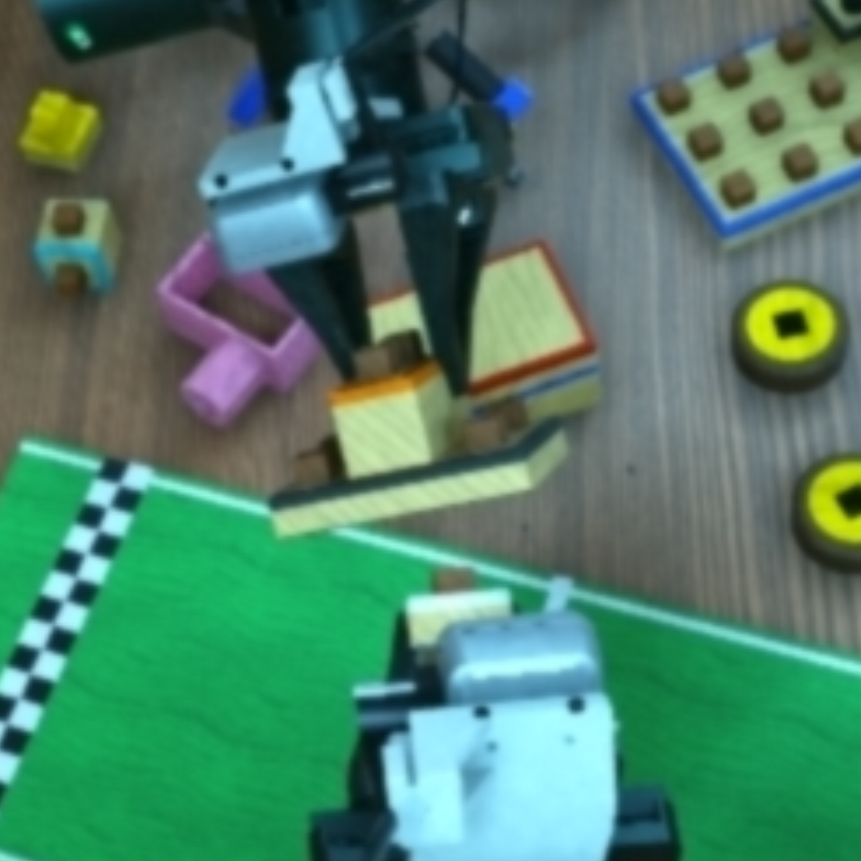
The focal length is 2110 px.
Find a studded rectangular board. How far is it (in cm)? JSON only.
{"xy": [799, 159], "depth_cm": 97.6}
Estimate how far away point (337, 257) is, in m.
0.781
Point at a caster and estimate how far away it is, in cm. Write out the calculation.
Pixel: (831, 540)
Opposite edges: (854, 451), (854, 574)
Apparent span = 574 - 451 = 123 px
Physical span ≈ 5.4 cm
Distance from the camera = focal length × physical span / apparent span = 2110 × 5.4 / 123 = 92.6 cm
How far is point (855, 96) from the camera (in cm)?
100.3
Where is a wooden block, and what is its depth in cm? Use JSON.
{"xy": [386, 432], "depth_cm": 72.9}
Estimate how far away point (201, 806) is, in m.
0.887
